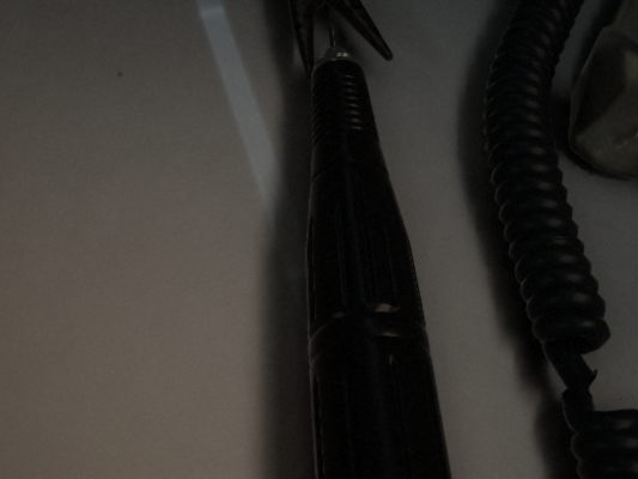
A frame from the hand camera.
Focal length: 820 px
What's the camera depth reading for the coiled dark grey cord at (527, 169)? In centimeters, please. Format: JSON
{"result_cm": 17.3}
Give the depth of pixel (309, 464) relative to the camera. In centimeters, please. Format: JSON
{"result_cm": 15.4}
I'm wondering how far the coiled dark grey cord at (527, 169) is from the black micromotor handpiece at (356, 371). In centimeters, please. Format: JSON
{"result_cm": 6.3}
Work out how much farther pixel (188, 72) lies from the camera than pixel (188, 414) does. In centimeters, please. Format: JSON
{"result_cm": 4.6}
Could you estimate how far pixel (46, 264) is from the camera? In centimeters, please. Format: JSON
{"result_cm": 17.6}
